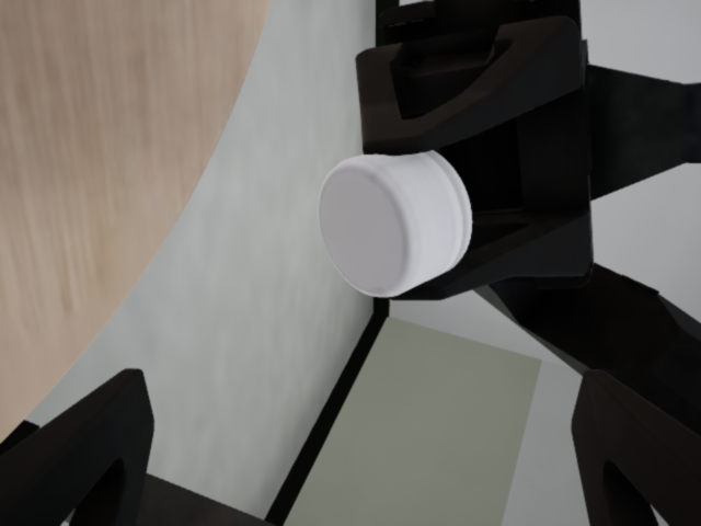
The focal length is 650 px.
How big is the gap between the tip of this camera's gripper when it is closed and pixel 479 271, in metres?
0.06

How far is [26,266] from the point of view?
0.34 m

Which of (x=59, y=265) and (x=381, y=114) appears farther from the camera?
(x=59, y=265)

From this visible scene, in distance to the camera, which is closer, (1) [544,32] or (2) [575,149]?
(1) [544,32]

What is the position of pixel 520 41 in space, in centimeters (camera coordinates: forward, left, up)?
(17.6, -4.6, 6.0)

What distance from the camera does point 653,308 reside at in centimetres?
52.7

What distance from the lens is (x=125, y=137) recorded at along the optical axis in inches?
15.19

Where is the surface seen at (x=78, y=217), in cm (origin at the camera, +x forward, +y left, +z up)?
(36.5, 15.3, 2.6)

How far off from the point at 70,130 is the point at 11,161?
0.04 metres

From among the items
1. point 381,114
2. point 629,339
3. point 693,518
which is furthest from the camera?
point 629,339

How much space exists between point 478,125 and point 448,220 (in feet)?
0.09

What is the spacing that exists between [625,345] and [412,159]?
442mm

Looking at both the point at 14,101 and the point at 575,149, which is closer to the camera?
the point at 575,149

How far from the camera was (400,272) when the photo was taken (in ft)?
0.46

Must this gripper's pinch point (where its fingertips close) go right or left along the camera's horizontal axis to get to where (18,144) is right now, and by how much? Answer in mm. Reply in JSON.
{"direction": "left", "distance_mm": 163}

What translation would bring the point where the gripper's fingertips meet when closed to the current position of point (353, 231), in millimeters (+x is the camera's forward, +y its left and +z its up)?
(33, 1, 30)

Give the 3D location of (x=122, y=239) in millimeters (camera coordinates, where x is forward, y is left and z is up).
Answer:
(406, 143, 15)

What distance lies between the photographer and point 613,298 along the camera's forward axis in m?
0.55

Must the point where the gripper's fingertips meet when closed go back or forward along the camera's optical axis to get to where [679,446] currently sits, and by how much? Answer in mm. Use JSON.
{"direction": "back", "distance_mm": 31}

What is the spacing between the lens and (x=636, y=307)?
0.54 metres

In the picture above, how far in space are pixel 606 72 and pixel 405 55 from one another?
67mm

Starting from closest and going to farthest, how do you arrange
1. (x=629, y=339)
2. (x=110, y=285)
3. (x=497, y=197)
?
(x=497, y=197), (x=110, y=285), (x=629, y=339)

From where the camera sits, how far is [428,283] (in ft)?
0.50

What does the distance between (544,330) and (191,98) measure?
353 millimetres

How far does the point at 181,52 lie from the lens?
416 millimetres

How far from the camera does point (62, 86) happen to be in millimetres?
331

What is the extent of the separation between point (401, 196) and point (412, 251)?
0.01 m
